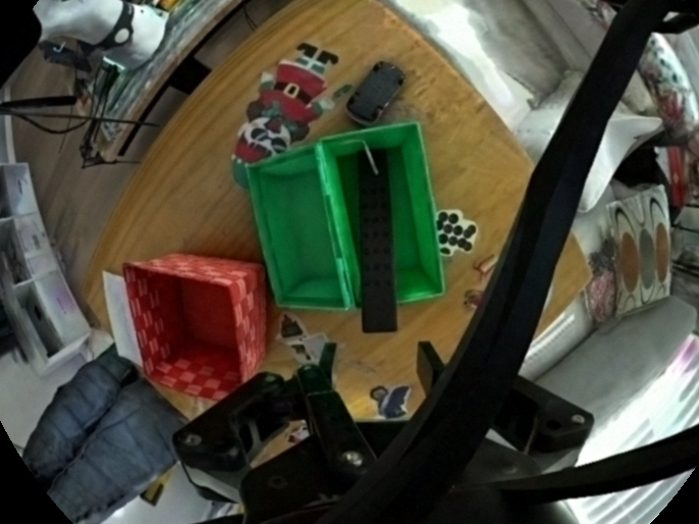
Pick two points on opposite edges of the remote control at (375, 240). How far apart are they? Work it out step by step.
Actual span ~ 2.7 cm
Endpoints: (359, 241), (393, 240)
Span in pixels = sqrt((393 - 359)**2 + (241 - 240)**2) = 34 px
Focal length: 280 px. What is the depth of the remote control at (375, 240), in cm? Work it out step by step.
Depth = focal length * actual span / span in pixels = 280 * 2.7 / 34 = 22.2 cm
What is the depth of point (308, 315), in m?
0.286
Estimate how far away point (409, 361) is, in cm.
29.7
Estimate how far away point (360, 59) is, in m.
0.239
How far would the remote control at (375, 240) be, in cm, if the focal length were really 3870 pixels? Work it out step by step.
Depth = focal length * actual span / span in pixels = 3870 * 2.7 / 34 = 307.3 cm
